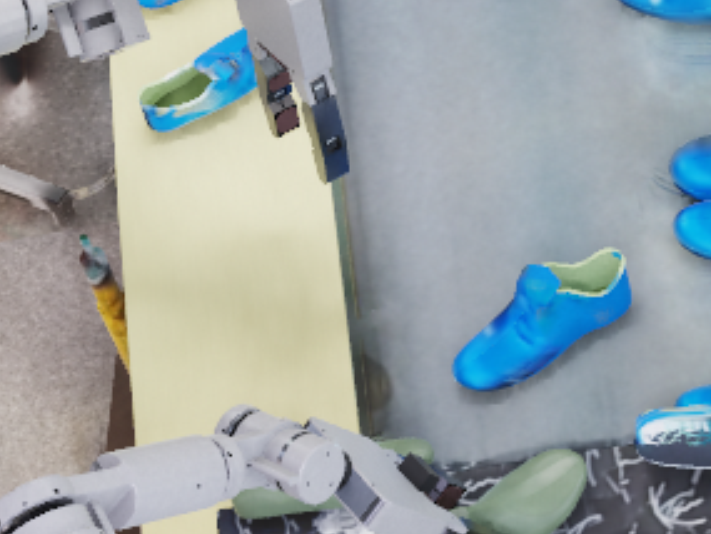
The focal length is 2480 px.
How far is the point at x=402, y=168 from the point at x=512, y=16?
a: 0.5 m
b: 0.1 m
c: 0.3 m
c
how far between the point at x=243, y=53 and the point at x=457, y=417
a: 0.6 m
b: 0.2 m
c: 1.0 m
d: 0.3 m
a
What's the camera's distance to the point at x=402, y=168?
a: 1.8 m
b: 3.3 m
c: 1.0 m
b
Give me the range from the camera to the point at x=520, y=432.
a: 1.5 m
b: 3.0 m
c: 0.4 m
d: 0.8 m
b
